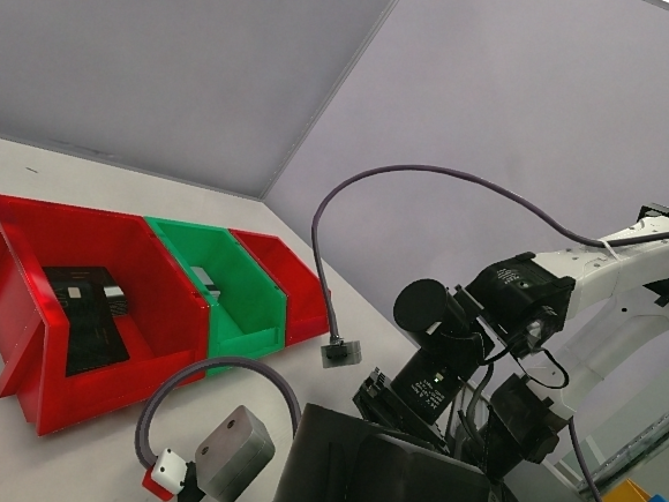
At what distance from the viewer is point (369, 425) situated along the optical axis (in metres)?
0.119

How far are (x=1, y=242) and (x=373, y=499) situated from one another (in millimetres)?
308

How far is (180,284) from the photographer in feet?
1.042

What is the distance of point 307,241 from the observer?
1004mm

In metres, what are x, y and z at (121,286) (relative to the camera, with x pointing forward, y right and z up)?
(0.358, -0.223, -0.037)

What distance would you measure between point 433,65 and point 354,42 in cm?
22.0

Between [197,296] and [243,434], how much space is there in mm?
147

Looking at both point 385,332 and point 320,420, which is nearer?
point 320,420

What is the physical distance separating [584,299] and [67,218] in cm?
49.9

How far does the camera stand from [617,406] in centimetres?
68.5

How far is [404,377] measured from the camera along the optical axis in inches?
13.49

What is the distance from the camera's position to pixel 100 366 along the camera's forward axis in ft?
0.938

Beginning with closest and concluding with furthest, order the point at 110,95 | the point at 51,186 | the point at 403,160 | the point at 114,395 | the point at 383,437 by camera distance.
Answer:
the point at 383,437 → the point at 114,395 → the point at 51,186 → the point at 110,95 → the point at 403,160

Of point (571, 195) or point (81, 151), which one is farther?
point (571, 195)

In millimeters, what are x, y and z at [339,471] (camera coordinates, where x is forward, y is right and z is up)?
(112, 2, -73)

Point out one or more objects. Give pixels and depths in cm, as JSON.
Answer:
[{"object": "red bin", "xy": [14, 294], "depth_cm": 24.8}, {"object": "green bin", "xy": [253, 300], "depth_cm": 43.2}, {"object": "black credit card", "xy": [118, 296], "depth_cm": 34.5}]

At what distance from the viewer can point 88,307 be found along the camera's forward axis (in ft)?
1.015

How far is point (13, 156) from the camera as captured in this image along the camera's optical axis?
1.460 ft
